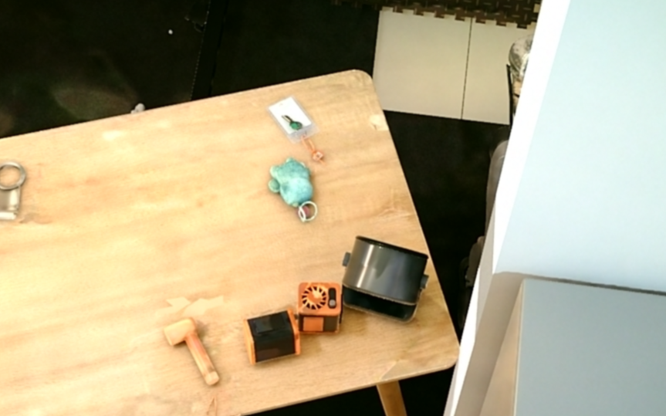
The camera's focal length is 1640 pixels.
I'm trying to figure out how much farther back pixel x=454, y=312 is than the teal plush keychain located at x=290, y=190. Any idea? Reply in plain English. -> Depth-wise, pixel x=454, y=312 exceeds the teal plush keychain located at x=290, y=190 by 2.5 feet.
I'd like the distance from the camera to the dark grey cylinder located at x=381, y=282. Reply in plain English. -> Looking through the camera, the dark grey cylinder located at x=381, y=282 is about 9.9 feet away.
Pixel x=72, y=378 and pixel x=384, y=55: which of them is farther from the lens? Reply in plain English. -> Ranking pixel x=72, y=378 and pixel x=384, y=55 by depth, the farther comes out as pixel x=384, y=55.
